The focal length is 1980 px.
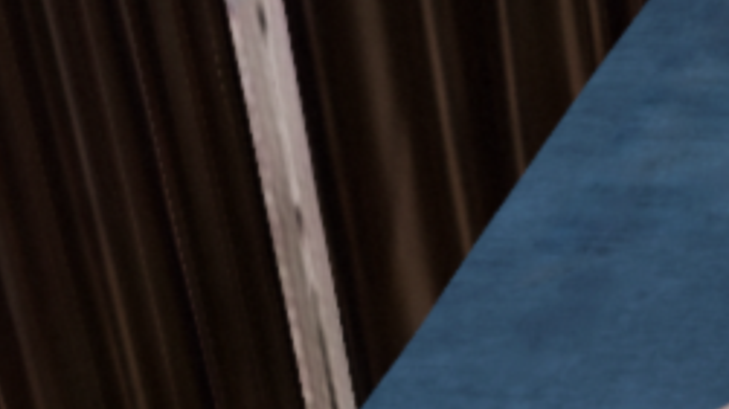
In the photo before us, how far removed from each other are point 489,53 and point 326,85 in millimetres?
120

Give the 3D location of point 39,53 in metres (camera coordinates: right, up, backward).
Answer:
(-0.115, 0.053, -0.704)

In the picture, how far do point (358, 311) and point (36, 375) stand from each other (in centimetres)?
48.5

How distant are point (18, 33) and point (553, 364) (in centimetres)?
30.4

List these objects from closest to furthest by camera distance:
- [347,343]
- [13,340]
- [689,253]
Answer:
[689,253], [13,340], [347,343]

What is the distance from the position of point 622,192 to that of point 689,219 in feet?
0.078

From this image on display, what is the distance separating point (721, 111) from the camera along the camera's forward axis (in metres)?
0.542

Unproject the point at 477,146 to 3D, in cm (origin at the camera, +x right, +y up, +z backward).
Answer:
(6.7, 3.4, -116.6)

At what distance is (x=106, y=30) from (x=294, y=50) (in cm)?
28.0

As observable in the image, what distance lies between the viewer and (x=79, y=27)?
0.754 m

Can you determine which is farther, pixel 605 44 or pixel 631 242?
pixel 605 44

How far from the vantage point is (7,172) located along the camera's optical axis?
2.157ft

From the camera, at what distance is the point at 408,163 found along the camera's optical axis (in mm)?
1132

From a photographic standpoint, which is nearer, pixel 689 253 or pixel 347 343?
pixel 689 253

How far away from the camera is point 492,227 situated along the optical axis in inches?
19.78

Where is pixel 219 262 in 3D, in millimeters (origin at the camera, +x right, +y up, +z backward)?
(-69, -28, -943)

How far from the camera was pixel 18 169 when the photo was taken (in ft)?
2.191

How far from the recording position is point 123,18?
81.4 centimetres

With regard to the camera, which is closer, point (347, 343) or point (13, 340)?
point (13, 340)

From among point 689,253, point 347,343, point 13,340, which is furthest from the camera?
point 347,343

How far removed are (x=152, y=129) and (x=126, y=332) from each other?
104 mm

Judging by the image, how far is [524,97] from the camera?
1.180 m

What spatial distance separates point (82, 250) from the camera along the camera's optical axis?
0.727 meters
